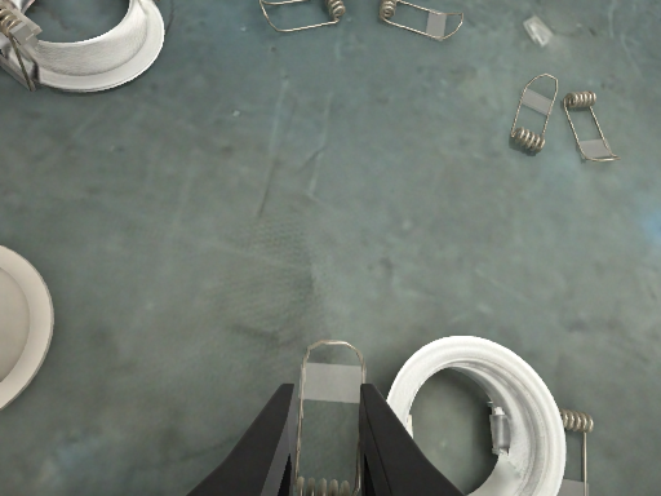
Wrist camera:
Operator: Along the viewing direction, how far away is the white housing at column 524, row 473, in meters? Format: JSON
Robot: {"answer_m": 0.139}
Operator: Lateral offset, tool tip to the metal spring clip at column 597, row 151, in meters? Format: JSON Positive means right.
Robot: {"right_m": 0.128}
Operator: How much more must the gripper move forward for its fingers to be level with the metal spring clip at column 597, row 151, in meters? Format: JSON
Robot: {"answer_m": 0.131}
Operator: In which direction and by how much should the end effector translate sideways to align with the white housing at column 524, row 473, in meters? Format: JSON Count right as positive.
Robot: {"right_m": 0.062}
